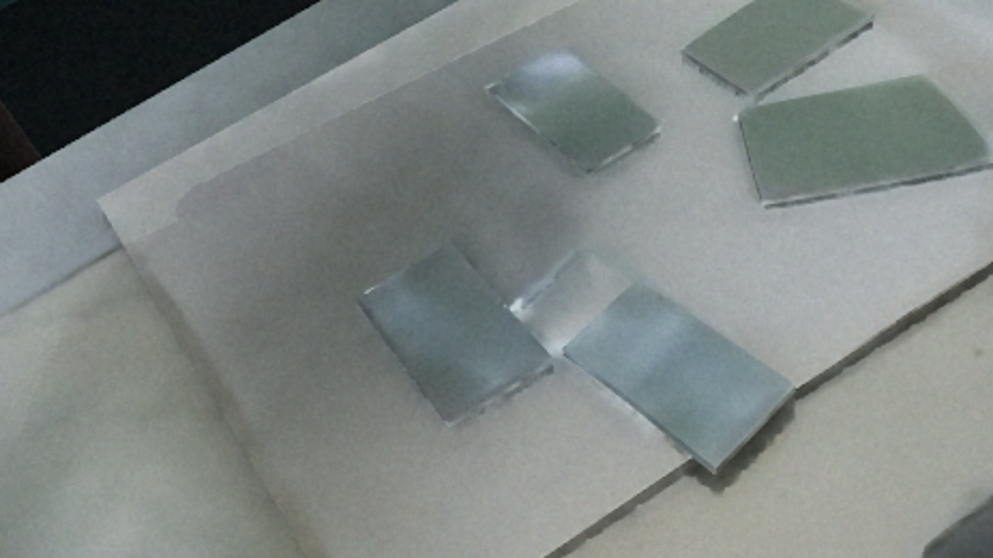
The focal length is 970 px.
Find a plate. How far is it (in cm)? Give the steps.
Position in the image: (837, 131)
Edges: (748, 159), (964, 117)
Apparent size = sqrt((964 - 748)**2 + (159 - 117)**2) = 220 px
Actual size ~ 3.8 cm
Depth = focal length * actual size / apparent size = 970 * 3.8 / 220 = 16.8 cm
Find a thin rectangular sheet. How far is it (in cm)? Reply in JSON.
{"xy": [472, 511], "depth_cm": 14.9}
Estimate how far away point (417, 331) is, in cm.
16.7
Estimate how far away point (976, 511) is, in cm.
12.6
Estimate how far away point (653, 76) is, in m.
0.192
